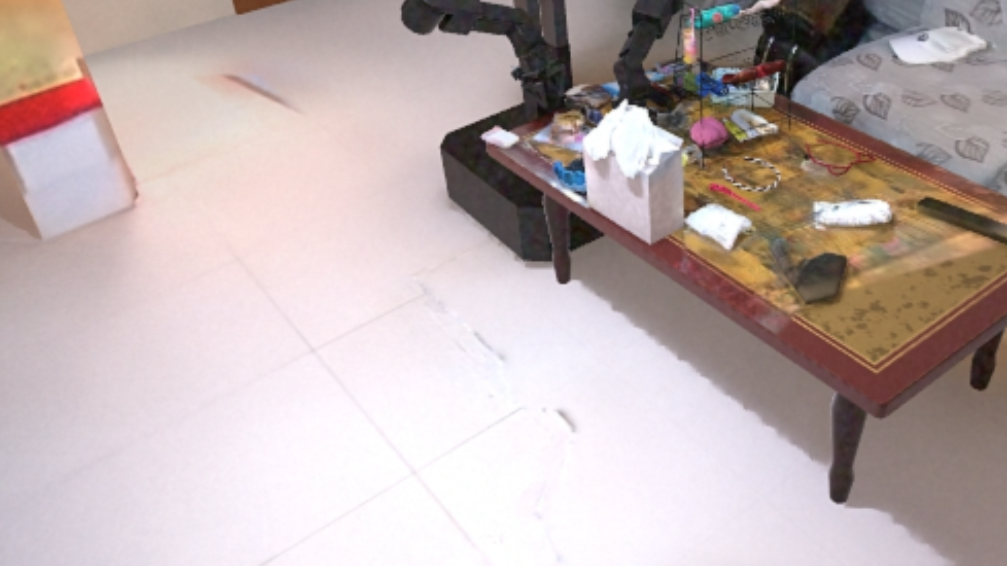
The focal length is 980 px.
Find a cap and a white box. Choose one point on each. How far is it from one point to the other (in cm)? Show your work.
Cap: pixel (913, 46), depth: about 325.0 cm
White box: pixel (645, 178), depth: about 226.6 cm
Difference across the image: about 107.7 cm
Depth difference = 325.0 - 226.6 = 98.4 cm
Straight-line distance = sqrt(difference across the image^2 + depth difference^2) = sqrt(107.7^2 + 98.4^2) = 145.9 cm
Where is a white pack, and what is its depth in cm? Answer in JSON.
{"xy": [715, 221], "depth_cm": 237.2}
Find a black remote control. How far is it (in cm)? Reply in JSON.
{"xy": [987, 227], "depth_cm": 228.0}
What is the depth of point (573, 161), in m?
2.62
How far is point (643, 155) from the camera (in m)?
2.26
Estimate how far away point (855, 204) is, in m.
2.40
